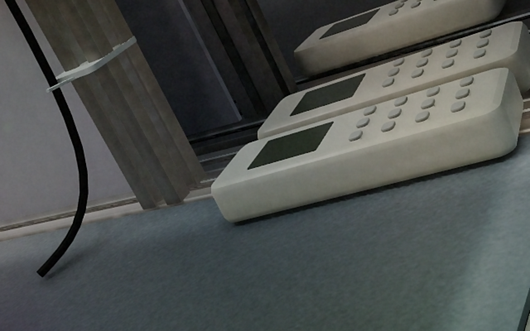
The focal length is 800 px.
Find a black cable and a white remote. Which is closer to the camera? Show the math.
Black cable: pixel (43, 271), depth ~ 41.6 cm
White remote: pixel (447, 137), depth ~ 30.9 cm
Compare the depths: 30.9 < 41.6
Closer to the camera: white remote
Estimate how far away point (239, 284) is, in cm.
31.5
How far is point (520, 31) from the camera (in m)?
0.366
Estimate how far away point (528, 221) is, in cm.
26.2
